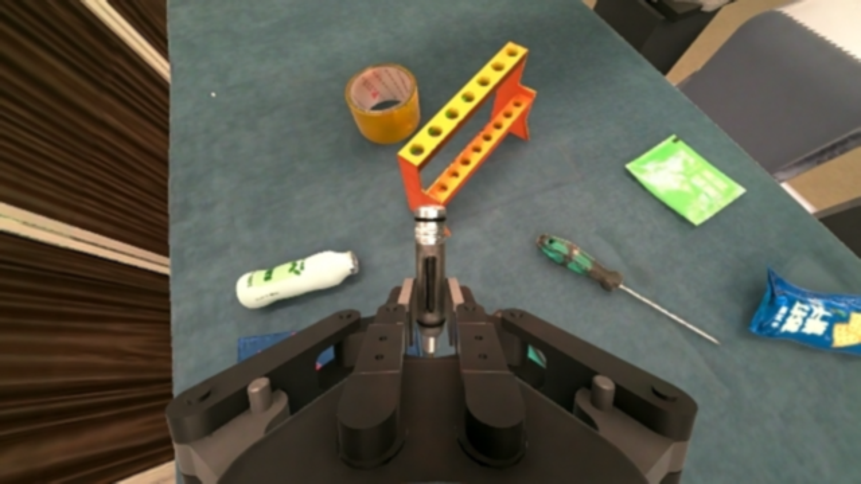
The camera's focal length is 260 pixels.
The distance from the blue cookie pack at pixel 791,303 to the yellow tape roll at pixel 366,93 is 0.50 m.
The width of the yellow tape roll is 0.08 m.
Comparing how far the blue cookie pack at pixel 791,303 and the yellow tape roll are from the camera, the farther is the yellow tape roll.
